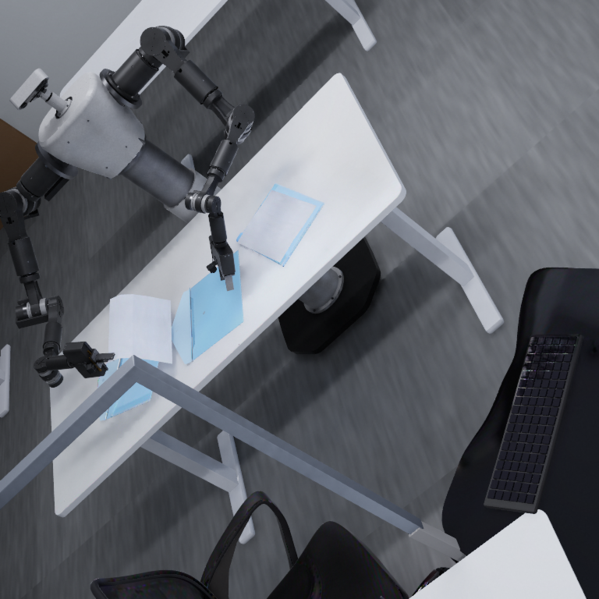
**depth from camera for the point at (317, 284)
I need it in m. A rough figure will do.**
4.3 m

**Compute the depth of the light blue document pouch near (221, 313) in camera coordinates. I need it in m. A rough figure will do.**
3.5 m

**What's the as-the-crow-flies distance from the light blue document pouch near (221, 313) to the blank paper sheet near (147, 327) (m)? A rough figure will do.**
0.3 m

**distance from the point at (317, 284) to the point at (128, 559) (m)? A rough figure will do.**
1.4 m

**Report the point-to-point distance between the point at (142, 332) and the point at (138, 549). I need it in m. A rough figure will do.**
1.4 m

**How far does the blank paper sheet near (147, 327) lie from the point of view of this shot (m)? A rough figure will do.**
3.6 m

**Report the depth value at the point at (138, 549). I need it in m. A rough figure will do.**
4.6 m

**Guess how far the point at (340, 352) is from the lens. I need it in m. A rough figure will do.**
4.3 m

